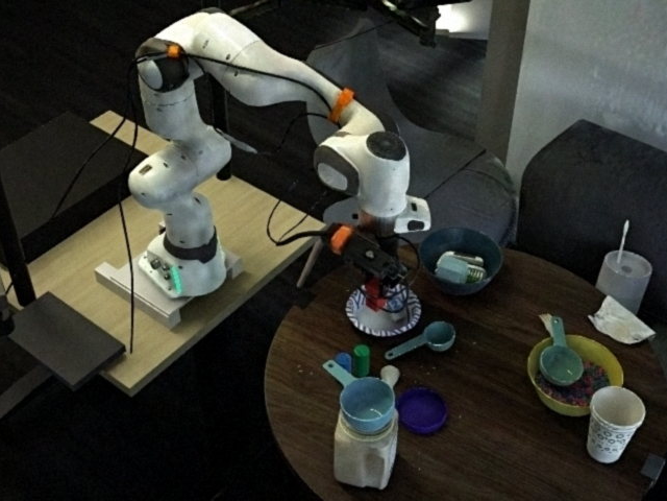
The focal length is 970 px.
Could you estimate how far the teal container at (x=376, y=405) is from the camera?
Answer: 1.64 m.
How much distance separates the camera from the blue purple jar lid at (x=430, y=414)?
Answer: 1.79 m.
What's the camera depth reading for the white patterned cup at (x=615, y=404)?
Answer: 1.71 m.
